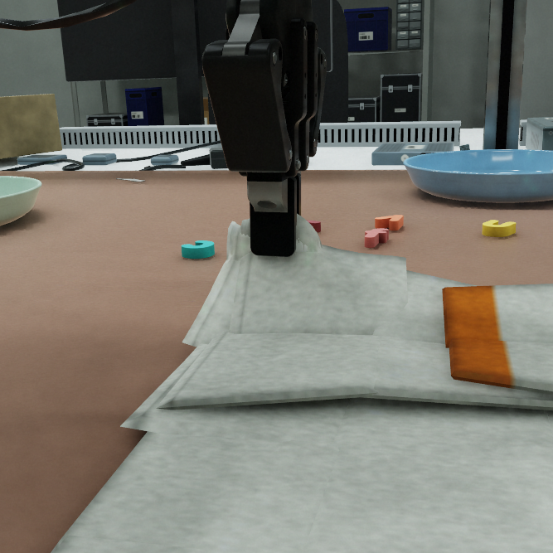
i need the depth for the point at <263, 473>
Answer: 241mm.
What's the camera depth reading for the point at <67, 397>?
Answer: 316mm.
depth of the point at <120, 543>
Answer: 206mm.
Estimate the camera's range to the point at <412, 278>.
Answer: 353mm.
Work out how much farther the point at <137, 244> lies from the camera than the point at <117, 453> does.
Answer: 332mm.
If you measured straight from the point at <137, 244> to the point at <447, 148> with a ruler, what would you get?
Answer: 631mm.
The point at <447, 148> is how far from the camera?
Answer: 1089mm.
